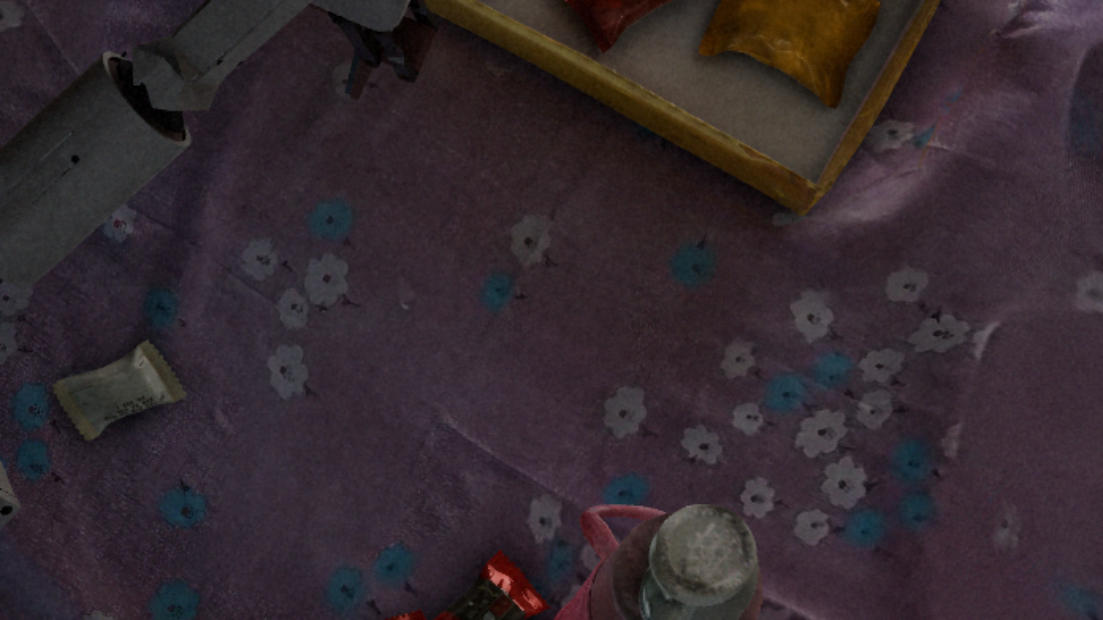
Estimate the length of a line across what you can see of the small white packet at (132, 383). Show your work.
Actual size: about 5.6 cm
Edges: (66, 414), (171, 366)
Apparent size = sqrt((171 - 66)^2 + (414 - 366)^2) = 115 px
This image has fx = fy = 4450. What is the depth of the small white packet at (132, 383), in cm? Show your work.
Distance = focal length * actual size / apparent size = 4450 * 5.6 / 115 = 216.7 cm
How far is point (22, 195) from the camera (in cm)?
187.4
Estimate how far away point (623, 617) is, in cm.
202.9
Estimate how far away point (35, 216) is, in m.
1.87
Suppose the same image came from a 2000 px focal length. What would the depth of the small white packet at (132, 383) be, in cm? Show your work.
Distance = focal length * actual size / apparent size = 2000 * 5.6 / 115 = 97.4 cm
